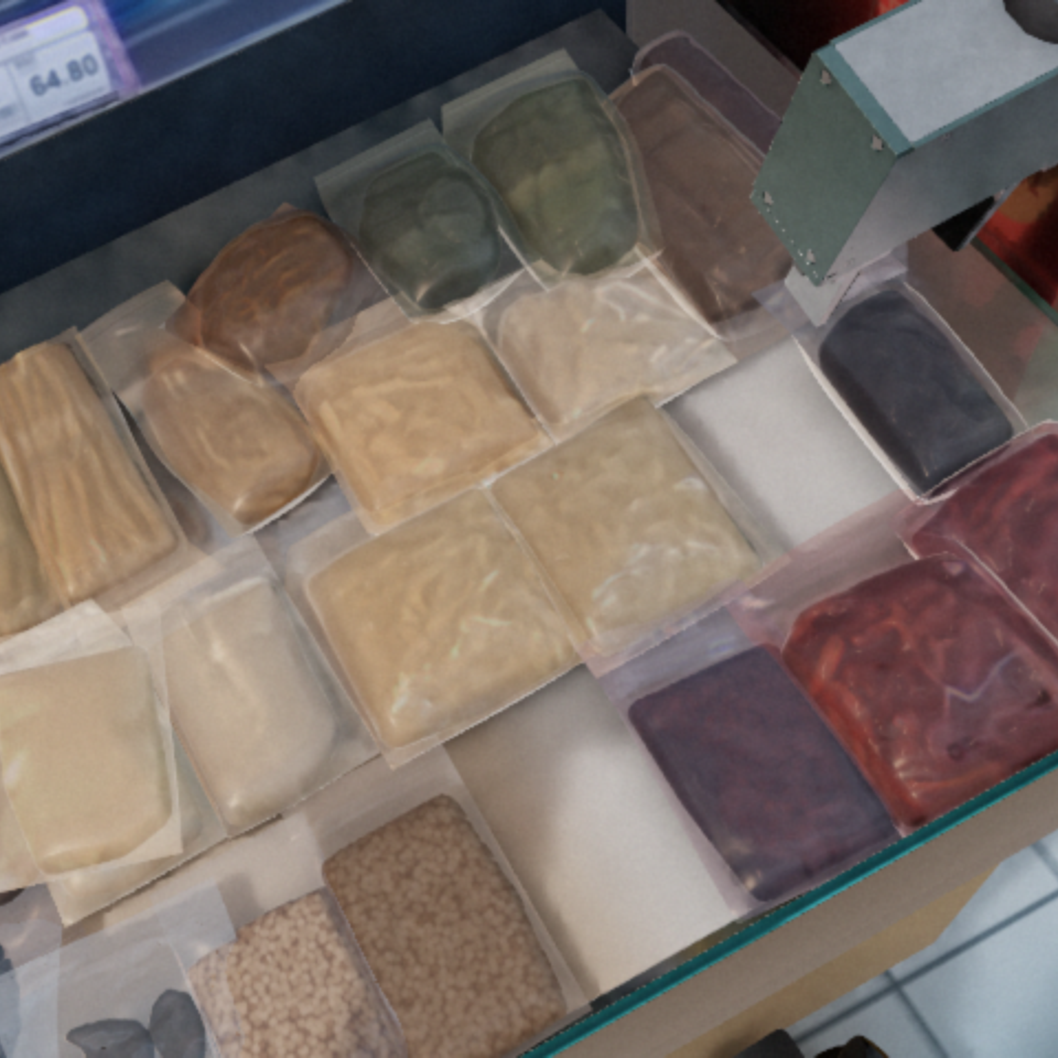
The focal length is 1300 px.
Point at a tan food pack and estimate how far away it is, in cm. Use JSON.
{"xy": [446, 391], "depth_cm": 71.6}
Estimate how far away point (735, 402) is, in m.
0.73
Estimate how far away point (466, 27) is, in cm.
87.5
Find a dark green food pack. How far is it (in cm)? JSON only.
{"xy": [446, 212], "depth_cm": 76.2}
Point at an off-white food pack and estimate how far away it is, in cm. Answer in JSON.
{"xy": [292, 719], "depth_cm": 64.2}
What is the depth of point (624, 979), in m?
0.58
